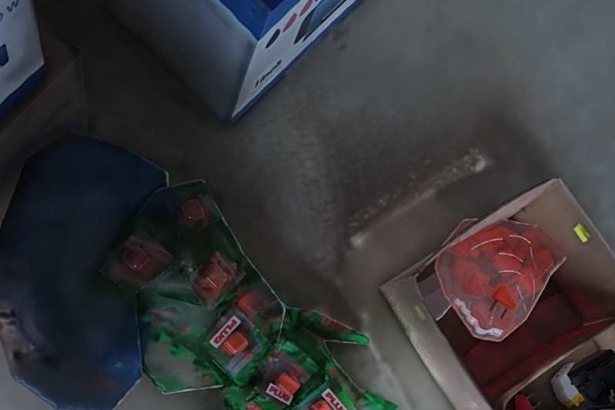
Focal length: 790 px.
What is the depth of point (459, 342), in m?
1.151
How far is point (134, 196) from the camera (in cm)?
100.9
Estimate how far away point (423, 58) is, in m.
1.232
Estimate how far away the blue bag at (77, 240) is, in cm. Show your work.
True span: about 34.5 cm
Edges: (55, 409), (92, 136)
Apparent span = sqrt((92 - 55)^2 + (409 - 136)^2) = 275 px
Depth = focal length * true span / apparent span = 790 * 34.5 / 275 = 99.1 cm
